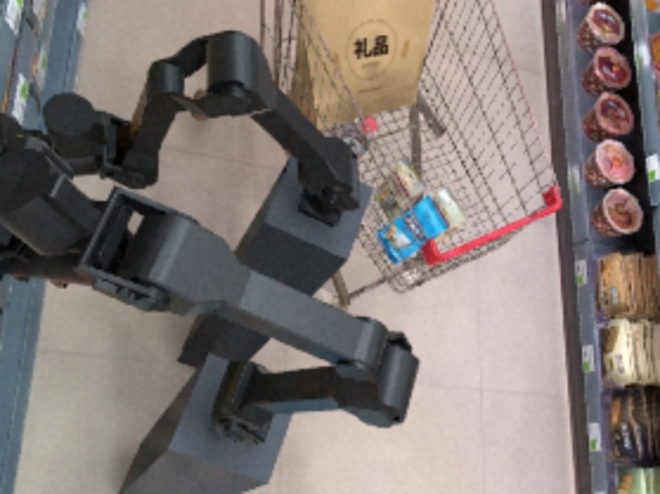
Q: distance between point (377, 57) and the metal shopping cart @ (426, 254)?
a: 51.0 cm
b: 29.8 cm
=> a
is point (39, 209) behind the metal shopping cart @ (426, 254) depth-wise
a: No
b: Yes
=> a
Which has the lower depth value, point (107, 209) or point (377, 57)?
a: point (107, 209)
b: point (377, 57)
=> a
